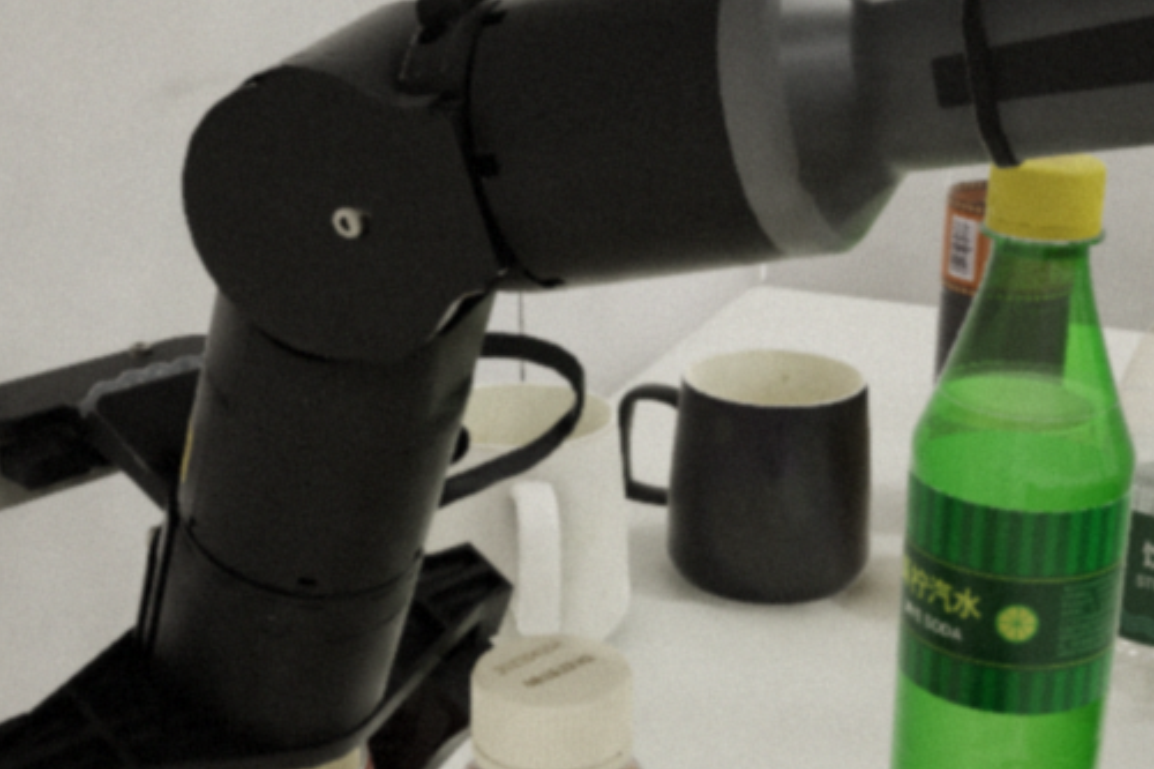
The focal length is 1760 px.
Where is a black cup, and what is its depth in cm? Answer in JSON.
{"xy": [778, 412], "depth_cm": 73.6}
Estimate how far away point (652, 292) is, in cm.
106.6
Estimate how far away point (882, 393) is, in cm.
103.8
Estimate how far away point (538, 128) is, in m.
0.305
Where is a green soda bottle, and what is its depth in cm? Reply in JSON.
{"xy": [1037, 596], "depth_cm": 46.5}
